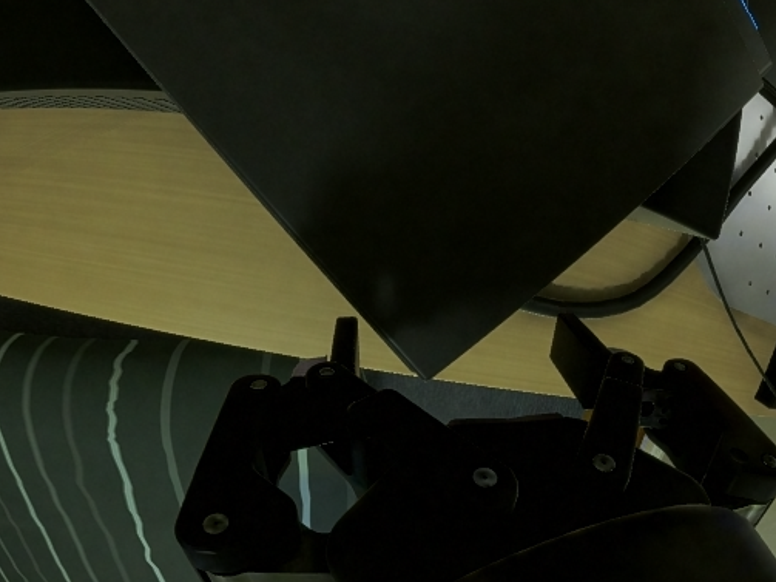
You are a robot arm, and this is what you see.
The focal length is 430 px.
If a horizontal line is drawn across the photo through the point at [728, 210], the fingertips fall below it.
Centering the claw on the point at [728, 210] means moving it 252 mm right and 48 mm up.
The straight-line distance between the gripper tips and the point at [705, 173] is 163 mm.
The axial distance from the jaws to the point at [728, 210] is 106 mm.
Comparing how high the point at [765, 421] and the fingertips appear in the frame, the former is lower.
